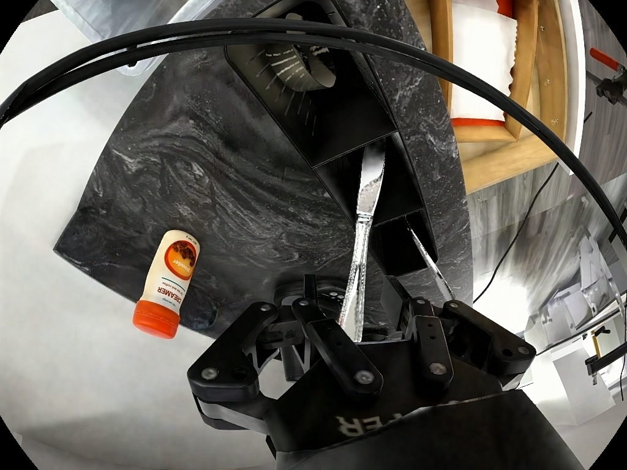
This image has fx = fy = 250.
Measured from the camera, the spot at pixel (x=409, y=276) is nineteen inches away.
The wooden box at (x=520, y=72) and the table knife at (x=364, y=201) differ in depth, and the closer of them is the table knife.
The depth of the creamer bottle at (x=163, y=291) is twelve inches.
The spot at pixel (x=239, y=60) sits four inches from the camera.
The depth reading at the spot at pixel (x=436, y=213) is thirteen inches.
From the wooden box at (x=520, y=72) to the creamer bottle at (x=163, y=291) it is twenty-five inches.
